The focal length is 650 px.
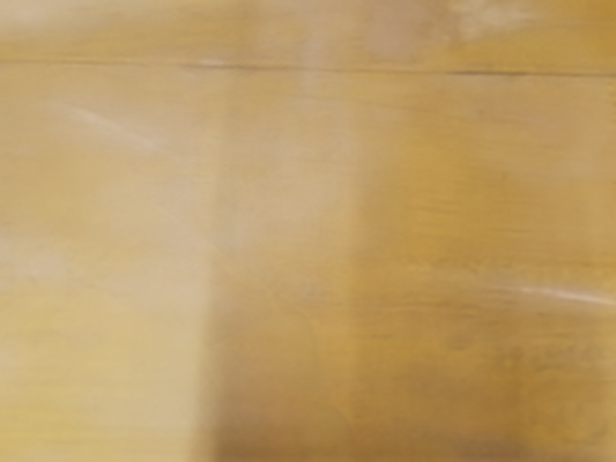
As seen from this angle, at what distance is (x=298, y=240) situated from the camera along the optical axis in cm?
17.8

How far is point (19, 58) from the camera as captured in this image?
19.8 cm

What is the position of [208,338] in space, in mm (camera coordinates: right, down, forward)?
(-26, 28, 168)

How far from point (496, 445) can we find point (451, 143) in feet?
0.27

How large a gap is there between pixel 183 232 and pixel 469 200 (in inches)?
3.19

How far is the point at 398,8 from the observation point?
0.678 ft

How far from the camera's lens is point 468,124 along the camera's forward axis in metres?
0.19

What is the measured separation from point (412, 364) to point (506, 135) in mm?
74

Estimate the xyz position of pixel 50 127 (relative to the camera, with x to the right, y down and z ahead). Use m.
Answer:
(-0.077, -0.031, 0.190)

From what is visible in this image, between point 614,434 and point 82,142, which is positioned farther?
point 82,142

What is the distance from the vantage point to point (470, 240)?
179 mm

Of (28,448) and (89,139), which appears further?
(89,139)

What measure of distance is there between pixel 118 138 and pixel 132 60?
0.089 feet

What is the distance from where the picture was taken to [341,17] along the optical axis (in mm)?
205

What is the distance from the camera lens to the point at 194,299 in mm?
172

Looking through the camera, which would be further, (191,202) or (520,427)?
(191,202)

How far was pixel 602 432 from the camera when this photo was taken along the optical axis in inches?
6.37

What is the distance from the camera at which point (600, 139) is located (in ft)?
0.63

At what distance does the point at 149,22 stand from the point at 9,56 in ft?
0.15

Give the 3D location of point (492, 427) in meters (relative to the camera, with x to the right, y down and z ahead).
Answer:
(0.046, 0.049, 0.162)
